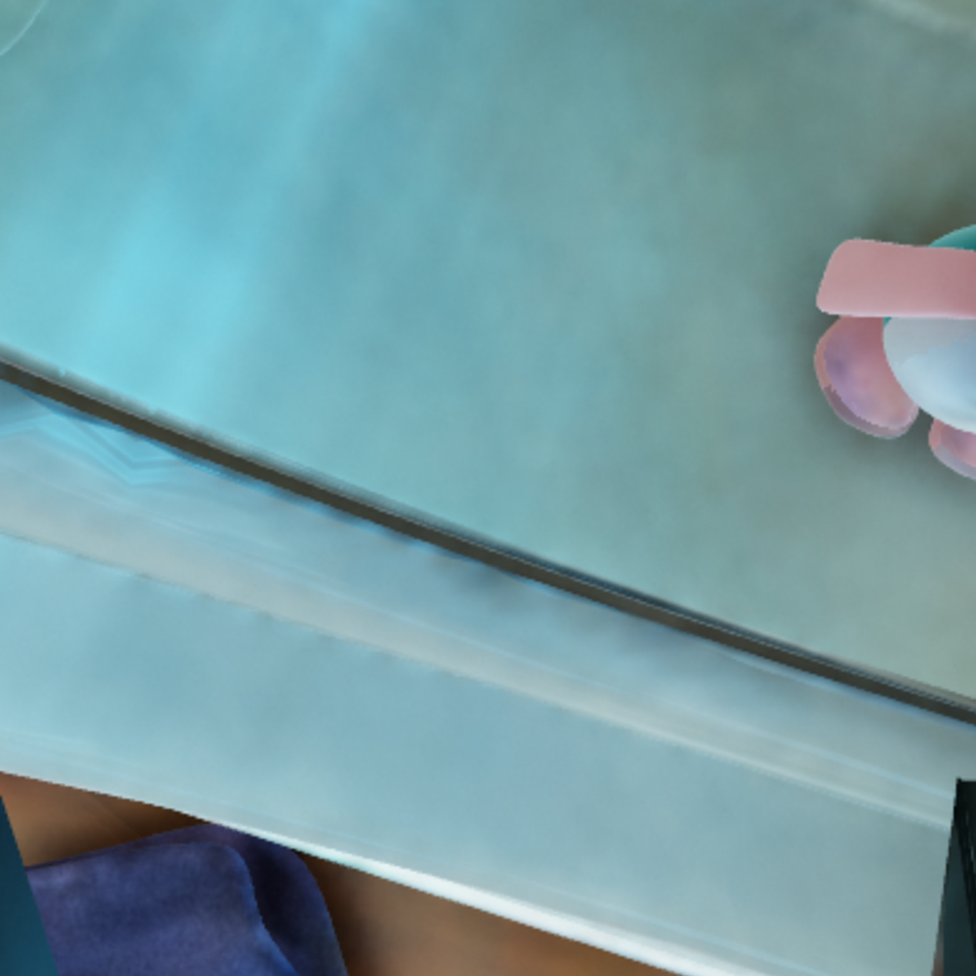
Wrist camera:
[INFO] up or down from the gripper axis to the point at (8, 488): Down.
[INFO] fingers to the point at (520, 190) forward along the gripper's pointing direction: 12.7 cm.
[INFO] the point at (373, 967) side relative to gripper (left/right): Left.
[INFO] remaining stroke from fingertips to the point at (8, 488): 7.5 cm.
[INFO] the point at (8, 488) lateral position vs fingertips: Left: 5.7 cm.
